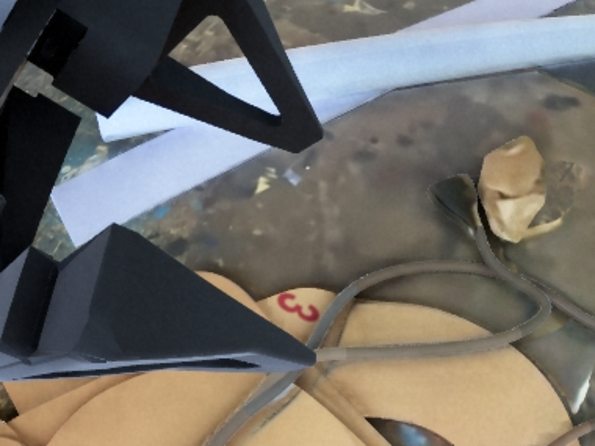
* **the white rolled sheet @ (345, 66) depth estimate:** 33 centimetres
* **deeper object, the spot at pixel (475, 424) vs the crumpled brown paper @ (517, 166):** the crumpled brown paper @ (517, 166)
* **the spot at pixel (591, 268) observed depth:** 29 centimetres
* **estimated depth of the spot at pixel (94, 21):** 8 centimetres
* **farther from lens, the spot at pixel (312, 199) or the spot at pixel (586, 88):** the spot at pixel (586, 88)
